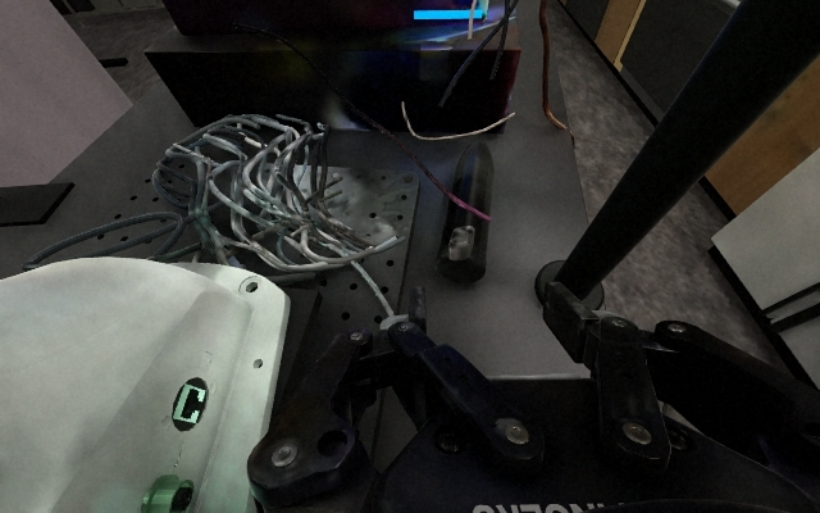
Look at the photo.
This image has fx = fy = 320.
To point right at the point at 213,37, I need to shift 26.3 cm to the left and 19.5 cm up.
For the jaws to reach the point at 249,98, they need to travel 23.4 cm to the left, 13.4 cm up and 25.7 cm forward.
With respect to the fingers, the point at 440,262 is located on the left.
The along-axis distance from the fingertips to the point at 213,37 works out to 25.4 cm.
